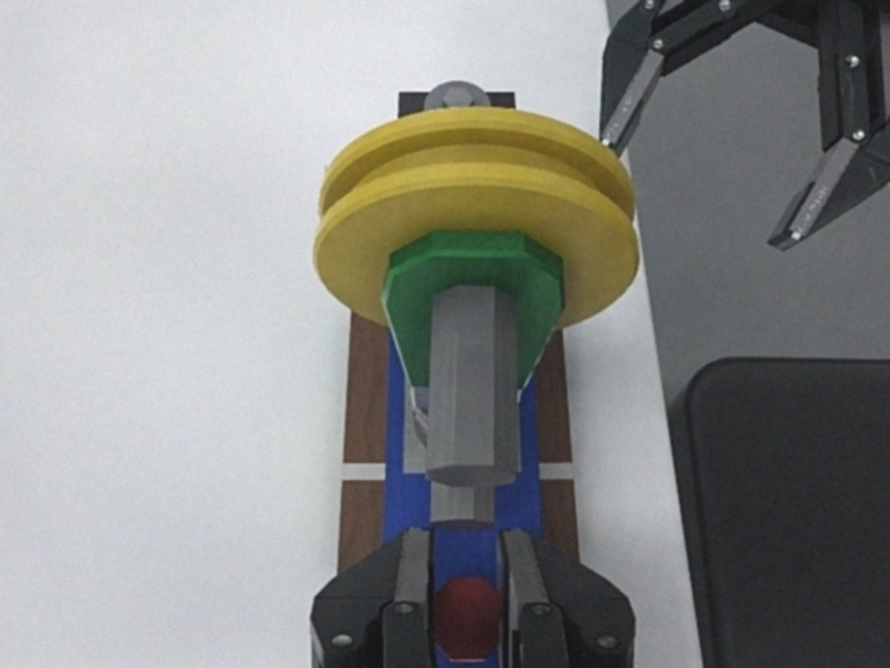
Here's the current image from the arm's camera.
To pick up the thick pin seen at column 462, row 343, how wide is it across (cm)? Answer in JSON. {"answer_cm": 1.4}
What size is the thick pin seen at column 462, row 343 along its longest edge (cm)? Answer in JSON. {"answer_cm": 3.2}
